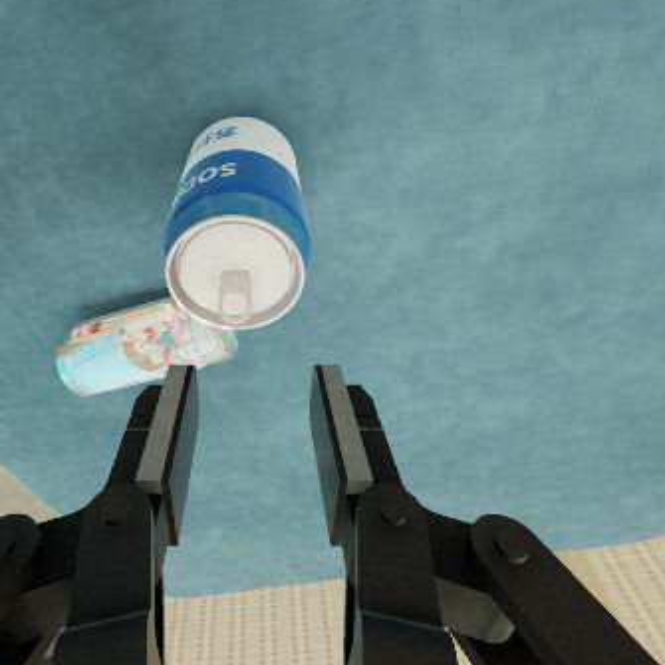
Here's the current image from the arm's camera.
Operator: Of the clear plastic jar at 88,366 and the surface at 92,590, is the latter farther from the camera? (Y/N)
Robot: N
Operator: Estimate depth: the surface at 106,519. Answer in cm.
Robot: Roughly 7.5 cm.
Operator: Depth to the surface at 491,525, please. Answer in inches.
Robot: 3.6 in.
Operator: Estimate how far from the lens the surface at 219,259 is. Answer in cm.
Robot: The depth is 16.4 cm.
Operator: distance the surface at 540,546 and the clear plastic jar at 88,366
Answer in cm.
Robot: It comes to 27.6 cm.
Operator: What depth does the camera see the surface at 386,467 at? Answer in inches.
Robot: The depth is 4.0 in.
